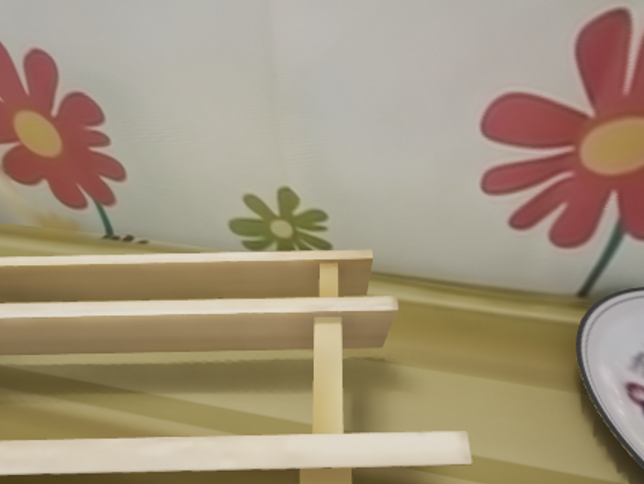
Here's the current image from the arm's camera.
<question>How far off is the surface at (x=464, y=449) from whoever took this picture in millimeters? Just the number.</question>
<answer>72</answer>
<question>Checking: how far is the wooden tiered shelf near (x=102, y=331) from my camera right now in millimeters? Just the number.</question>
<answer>158</answer>
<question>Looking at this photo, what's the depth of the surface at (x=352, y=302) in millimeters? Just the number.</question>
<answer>141</answer>
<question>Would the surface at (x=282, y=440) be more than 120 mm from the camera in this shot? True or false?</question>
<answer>false</answer>
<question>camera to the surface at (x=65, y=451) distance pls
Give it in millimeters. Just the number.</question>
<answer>74</answer>
